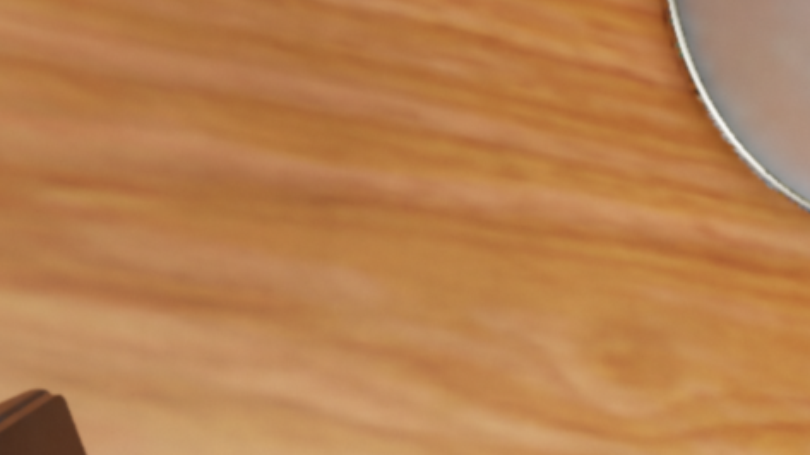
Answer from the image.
Looking at the image, is the spot at column 129, row 295 situated on the gripper's left or right?
Answer: left
Say how far the tool tip is from the spot at column 45, row 158.
Answer: 4.7 inches
Along the direction of approach, how far does the spot at column 750, row 348 lie ahead of the tips?
Answer: 3.6 inches
How far left or right should I steer the arm to line up with the spot at column 750, row 348?
Answer: right 2.1 inches
if the hand moves 2 inches straight ahead, does it still fall short of the spot at column 129, row 295
Answer: yes
